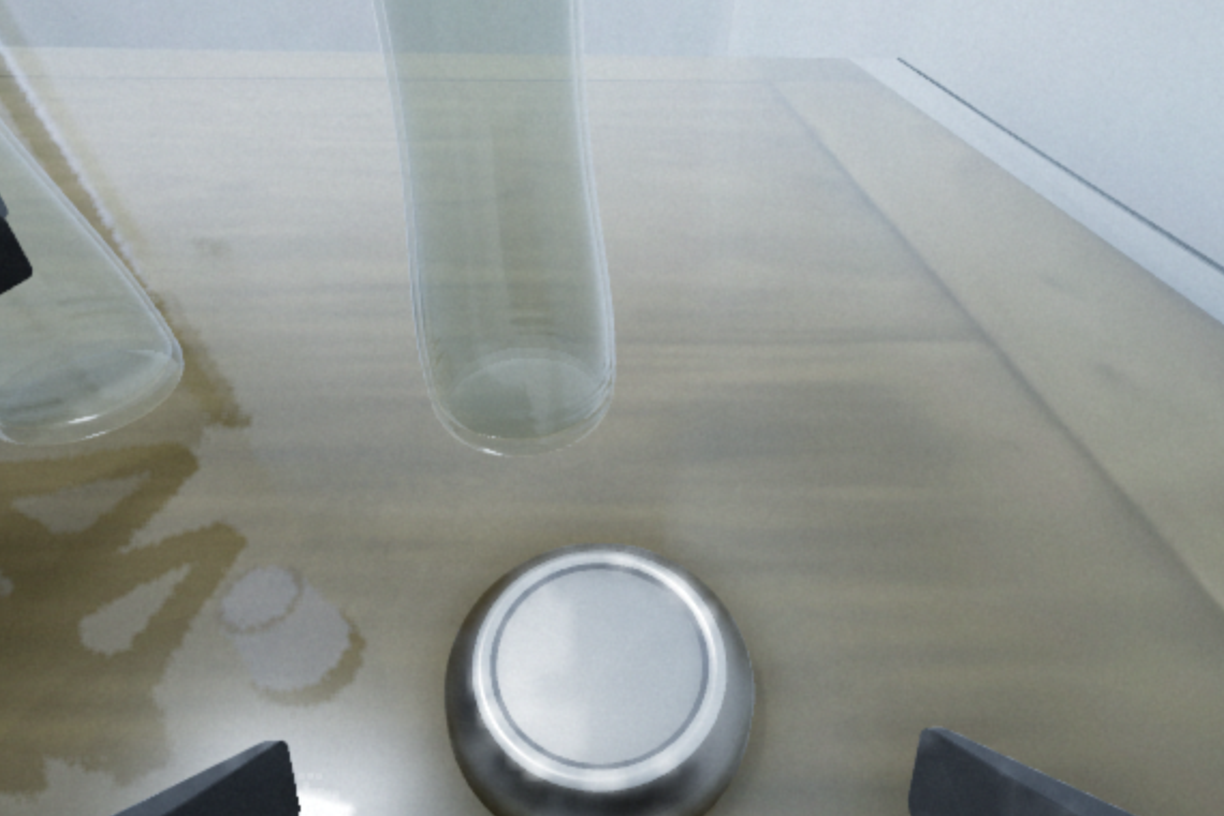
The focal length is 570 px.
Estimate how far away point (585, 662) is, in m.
0.111
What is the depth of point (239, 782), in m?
0.069
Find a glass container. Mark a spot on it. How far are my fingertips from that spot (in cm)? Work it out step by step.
Where the fingertips would meet: at (600, 772), depth ≈ 8.1 cm
Glass container: at (512, 284), depth ≈ 12.8 cm
Forward = object depth − fingertip depth = 12.8 − 8.1 = 4.7 cm
Right of the fingertips ≈ -2.0 cm
Down from the fingertips ≈ -8.6 cm
Distance = √(forward² + right² + down²) = √(4.7² + (-2.0)² + (-8.6)²) = 10.0 cm
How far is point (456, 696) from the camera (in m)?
0.108
